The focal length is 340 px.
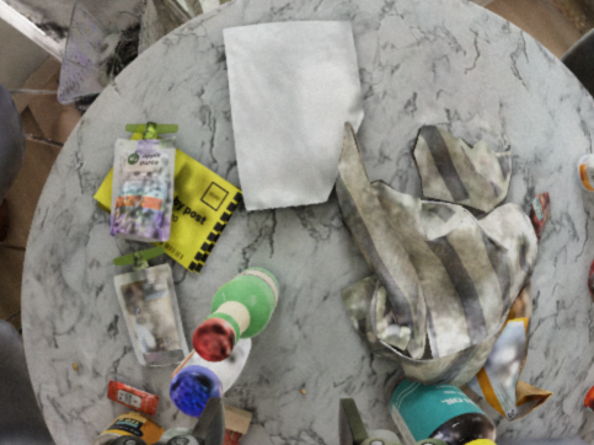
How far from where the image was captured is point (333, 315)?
361 millimetres

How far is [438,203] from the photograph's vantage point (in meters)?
0.311

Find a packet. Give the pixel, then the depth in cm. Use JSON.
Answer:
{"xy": [155, 348], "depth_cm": 33.1}

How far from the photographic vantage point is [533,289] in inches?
14.36

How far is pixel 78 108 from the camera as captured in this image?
1099mm

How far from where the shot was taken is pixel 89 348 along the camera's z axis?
1.165ft

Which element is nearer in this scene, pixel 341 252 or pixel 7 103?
pixel 341 252

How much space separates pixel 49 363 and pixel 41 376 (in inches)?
1.37

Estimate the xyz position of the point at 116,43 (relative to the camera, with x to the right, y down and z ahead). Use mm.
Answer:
(-661, -667, 1015)

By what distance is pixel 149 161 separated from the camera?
1.116ft

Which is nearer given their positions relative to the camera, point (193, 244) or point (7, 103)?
point (193, 244)

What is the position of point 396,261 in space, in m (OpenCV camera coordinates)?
(0.099, 0.038, 0.329)

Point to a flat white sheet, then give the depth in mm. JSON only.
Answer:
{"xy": [278, 70], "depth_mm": 350}

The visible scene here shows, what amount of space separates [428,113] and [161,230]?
12.86 inches

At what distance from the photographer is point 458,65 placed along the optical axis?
1.213 ft

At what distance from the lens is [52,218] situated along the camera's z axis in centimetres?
35.8

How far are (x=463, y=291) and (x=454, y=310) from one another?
0.84 inches

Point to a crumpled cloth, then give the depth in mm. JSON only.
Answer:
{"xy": [435, 259], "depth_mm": 324}

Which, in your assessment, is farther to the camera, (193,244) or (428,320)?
(193,244)

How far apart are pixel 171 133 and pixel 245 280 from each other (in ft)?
0.669
